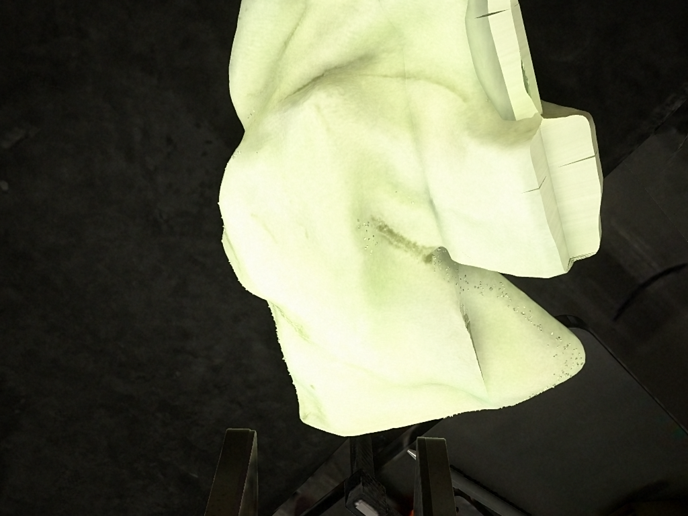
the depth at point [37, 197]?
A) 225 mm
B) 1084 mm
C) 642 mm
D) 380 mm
D
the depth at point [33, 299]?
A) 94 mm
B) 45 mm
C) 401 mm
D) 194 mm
C
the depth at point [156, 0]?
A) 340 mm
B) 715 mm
A
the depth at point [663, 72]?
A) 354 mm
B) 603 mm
A
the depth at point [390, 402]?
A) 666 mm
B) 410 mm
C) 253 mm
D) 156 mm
B
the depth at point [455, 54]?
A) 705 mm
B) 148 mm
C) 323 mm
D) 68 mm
C
